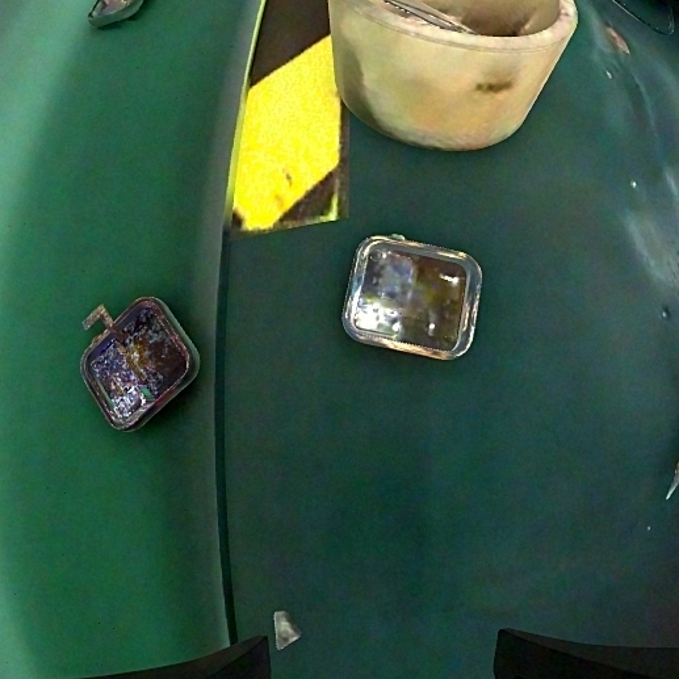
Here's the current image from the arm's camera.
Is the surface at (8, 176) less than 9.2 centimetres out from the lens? no
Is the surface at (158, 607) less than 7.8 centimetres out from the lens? no
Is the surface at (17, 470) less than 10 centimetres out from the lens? no
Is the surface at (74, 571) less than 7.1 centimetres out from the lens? no
